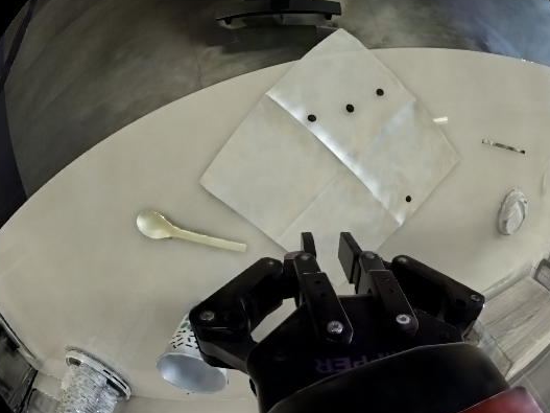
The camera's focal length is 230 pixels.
(1) What vertical jog, in the end effector's frame, puts the fingertips in line with the white paper towel at (350, 176)?
Solution: up 35 mm
(2) Looking at the wrist feed, should the fingers be moved up or down to point at point (102, 253)?
Solution: down
(3) How far left/right must the TCP travel to sit in line with the spoon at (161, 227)?
Solution: left 188 mm
(4) After a 300 mm push forward along its pointing axis, is the end effector still shy of the white paper towel at (350, 176)? Yes or no?
Solution: no
(5) Project the fingertip-to-spoon vector onto the approach axis: how long is it?
Solution: about 96 mm
(6) Along the gripper's pointing direction, how far is the fingertip plane from point (195, 150)?
Solution: about 98 mm
(7) In the picture from the camera on the wrist, what's the up/down difference between point (195, 150) and the gripper's direction line?
Solution: up 67 mm
(8) How far should I advance the hand so its fingertips are level with point (194, 108)?
Solution: about 96 mm
